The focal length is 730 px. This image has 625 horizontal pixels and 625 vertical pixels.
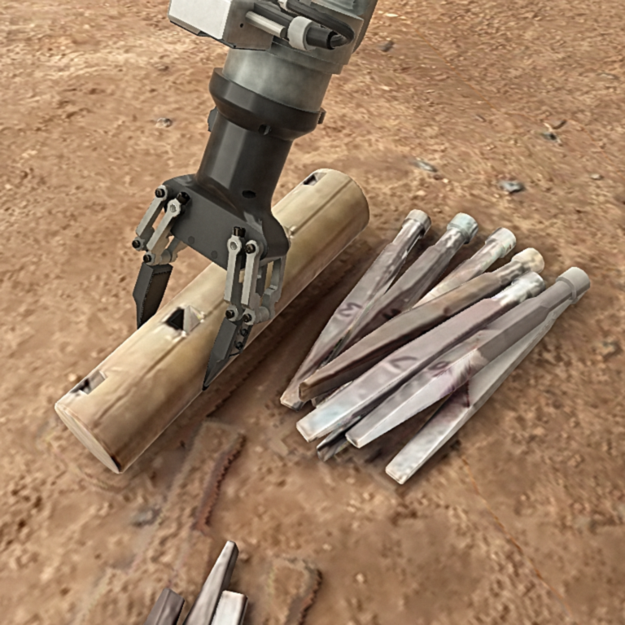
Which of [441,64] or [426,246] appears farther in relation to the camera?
[441,64]

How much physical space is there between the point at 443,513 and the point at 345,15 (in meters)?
0.301

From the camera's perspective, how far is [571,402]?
501 mm

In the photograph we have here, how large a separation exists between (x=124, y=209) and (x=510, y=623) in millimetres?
461

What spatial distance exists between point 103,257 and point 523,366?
0.354 m

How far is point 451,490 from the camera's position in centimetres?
46.9

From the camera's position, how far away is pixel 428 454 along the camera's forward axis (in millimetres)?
470

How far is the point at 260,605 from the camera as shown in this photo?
1.427ft

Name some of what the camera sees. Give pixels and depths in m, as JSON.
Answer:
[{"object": "tan wooden tube", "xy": [145, 387], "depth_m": 0.464}, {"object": "grey tapered bar", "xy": [439, 383], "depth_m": 0.481}]

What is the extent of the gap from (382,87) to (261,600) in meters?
0.556

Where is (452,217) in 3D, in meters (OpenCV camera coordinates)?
(0.118, -0.080, 0.618)

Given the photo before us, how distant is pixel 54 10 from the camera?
0.970 m

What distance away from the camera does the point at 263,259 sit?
446 mm

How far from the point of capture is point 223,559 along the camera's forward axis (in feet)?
1.437

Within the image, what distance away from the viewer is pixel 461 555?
1.453 ft

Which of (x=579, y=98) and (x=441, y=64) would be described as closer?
(x=579, y=98)

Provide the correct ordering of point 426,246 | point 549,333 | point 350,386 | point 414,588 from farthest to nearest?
1. point 426,246
2. point 549,333
3. point 350,386
4. point 414,588

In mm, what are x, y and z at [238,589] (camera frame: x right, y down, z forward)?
(-45, 167, 442)
